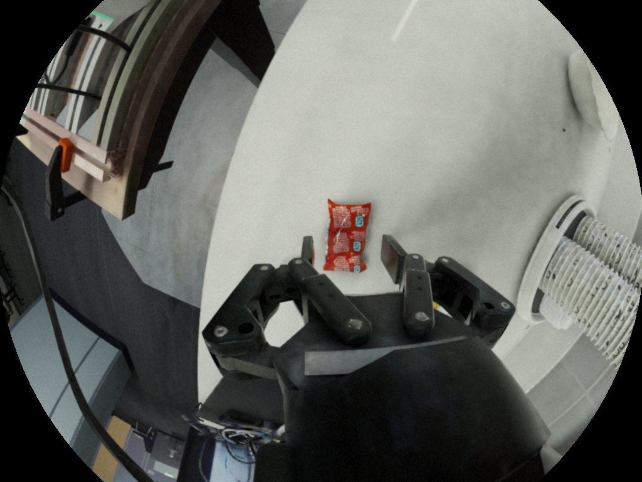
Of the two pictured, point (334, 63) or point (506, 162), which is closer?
point (334, 63)

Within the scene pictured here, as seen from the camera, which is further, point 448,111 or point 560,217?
point 560,217

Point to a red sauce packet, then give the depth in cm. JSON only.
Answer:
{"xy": [338, 246], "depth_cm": 18.4}

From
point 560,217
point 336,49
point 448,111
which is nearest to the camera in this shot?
point 336,49

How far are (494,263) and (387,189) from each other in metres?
0.177

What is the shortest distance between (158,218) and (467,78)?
1386 mm

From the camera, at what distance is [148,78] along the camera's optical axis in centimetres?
14.1

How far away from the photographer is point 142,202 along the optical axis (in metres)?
0.987

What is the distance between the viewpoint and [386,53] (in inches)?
4.98

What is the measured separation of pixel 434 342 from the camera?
0.065 meters

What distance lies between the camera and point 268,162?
0.162m

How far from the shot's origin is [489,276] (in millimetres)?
223

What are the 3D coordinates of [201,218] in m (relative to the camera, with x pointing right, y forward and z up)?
(-0.626, 1.053, 0.120)

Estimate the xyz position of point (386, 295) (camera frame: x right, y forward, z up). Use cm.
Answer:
(3.0, 9.8, -2.5)

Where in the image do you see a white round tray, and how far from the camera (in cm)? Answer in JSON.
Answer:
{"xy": [567, 212], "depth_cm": 16.4}

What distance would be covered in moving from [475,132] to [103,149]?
14.62 inches

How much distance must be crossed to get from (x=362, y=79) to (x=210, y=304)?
10.14 inches

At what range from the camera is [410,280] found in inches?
3.75

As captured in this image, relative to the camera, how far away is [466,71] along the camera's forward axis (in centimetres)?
12.9
